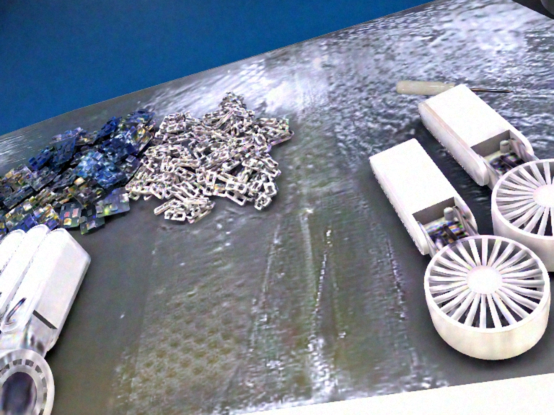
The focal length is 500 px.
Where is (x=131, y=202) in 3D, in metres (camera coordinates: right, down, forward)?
(-0.140, -0.004, 0.481)

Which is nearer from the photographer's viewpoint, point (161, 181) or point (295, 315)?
point (295, 315)

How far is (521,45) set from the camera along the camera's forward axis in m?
0.44

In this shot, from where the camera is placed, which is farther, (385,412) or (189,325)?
(189,325)

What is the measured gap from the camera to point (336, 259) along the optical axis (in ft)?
1.21

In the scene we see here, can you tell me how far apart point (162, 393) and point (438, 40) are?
0.40 metres

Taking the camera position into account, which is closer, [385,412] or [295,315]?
[385,412]

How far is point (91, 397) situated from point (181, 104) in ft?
1.04

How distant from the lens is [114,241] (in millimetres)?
456

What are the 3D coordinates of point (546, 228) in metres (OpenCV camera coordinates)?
(0.164, 0.013, 0.306)

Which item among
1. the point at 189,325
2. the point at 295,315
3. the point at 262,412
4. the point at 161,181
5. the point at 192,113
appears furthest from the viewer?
the point at 192,113

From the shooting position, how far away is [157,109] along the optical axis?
0.56m

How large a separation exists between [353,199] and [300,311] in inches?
3.97

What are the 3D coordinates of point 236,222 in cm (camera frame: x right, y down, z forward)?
(-3.4, 1.3, 42.1)

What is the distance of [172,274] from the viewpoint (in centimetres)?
41.0

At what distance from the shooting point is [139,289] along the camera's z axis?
412 mm

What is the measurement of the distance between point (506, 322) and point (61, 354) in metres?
0.33

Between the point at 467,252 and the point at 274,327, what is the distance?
138mm

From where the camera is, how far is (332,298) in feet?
1.15

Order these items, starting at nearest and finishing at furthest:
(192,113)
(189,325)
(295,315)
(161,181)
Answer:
(295,315)
(189,325)
(161,181)
(192,113)

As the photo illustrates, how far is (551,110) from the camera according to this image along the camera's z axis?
0.39 metres

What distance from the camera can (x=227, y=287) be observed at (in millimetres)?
384

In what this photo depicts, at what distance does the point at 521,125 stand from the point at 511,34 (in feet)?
0.38
